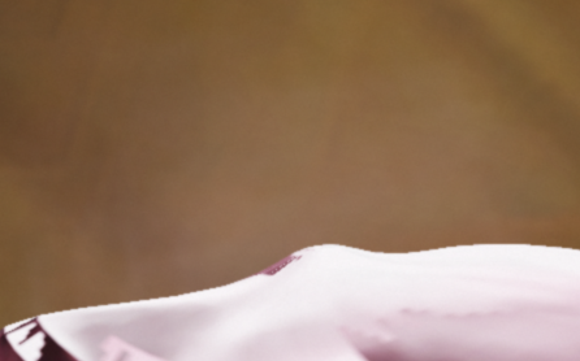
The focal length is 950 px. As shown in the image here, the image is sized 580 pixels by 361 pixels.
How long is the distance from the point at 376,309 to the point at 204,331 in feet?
0.039

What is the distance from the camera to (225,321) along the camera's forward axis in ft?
0.217

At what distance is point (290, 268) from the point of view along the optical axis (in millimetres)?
70

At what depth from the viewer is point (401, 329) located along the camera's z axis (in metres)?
0.061

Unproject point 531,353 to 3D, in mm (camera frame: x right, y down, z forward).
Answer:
(15, 10, 57)

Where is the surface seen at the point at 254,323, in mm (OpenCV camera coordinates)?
(-2, 10, 65)

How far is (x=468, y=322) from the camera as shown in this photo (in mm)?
60

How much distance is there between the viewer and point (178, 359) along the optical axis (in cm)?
6.5

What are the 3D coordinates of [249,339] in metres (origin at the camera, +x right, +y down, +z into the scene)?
(-0.003, 0.011, 0.064)

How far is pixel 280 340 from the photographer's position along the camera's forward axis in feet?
0.209

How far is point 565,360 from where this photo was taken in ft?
0.186

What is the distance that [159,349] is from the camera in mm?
66

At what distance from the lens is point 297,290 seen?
67 mm
